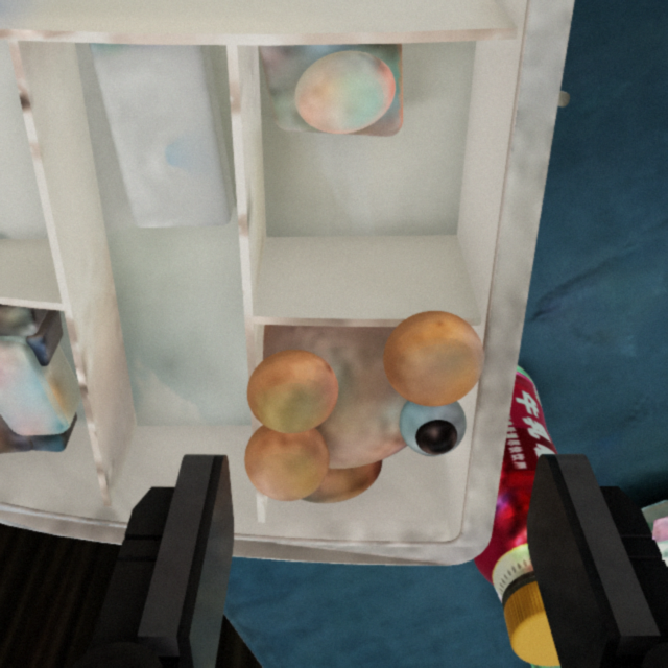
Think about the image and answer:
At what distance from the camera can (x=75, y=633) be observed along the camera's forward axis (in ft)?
3.641

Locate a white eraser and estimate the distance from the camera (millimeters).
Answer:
(177, 159), 171 millimeters

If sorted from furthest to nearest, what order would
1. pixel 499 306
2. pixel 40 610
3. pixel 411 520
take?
1. pixel 40 610
2. pixel 411 520
3. pixel 499 306

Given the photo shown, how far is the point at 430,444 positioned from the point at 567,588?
0.059 metres

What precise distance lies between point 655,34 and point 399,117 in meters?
0.262

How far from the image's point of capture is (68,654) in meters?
1.079

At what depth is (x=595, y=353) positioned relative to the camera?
459mm

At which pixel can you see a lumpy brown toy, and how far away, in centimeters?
(366,402), 17.2 centimeters

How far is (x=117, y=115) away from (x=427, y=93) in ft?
0.218

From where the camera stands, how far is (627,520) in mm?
124

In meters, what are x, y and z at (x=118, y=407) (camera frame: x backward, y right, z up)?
(-0.206, -0.055, -0.019)

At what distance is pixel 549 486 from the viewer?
128mm

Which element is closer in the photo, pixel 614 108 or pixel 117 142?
pixel 117 142

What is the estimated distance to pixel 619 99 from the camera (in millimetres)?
381

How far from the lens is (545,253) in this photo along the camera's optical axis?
1.391 feet

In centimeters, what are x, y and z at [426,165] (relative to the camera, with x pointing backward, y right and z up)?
(-18.6, 2.1, 3.9)

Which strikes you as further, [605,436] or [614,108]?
[605,436]

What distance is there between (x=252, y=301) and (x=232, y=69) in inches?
1.79

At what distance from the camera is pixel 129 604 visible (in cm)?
11.1
